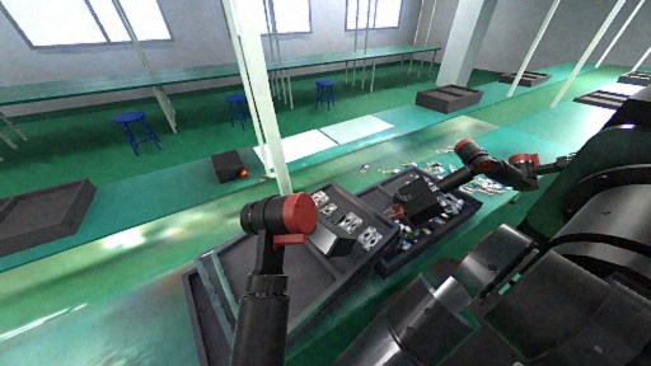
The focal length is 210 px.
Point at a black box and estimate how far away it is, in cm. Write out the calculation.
Pixel: (234, 165)
Edges: (215, 170), (242, 161)
Apparent size = sqrt((242 - 215)**2 + (170 - 161)**2) = 28 px
True size ~ 12.0 cm
Depth = focal length * true size / apparent size = 210 * 12.0 / 28 = 90.0 cm
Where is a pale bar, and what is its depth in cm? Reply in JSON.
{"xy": [270, 121], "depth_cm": 50.3}
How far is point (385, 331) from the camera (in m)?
0.18
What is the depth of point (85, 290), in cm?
58.5
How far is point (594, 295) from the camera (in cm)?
12.1
